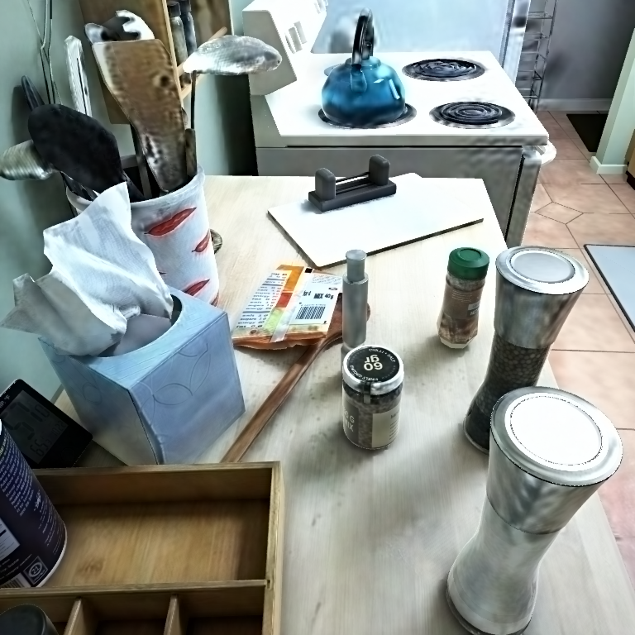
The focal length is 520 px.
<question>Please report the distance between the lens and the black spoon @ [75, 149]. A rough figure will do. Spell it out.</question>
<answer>Eighteen inches.</answer>
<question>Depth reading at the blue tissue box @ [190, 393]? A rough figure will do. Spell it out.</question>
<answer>Eighteen inches.</answer>
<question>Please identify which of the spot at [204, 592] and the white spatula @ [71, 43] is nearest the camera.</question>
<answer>The spot at [204, 592].</answer>
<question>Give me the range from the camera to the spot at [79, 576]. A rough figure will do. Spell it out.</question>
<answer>Sixteen inches.</answer>
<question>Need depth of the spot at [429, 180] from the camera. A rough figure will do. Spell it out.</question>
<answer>Thirty-eight inches.</answer>
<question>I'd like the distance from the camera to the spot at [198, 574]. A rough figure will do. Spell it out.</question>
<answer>Sixteen inches.</answer>
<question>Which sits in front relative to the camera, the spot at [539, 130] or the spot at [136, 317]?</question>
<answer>The spot at [136, 317].</answer>
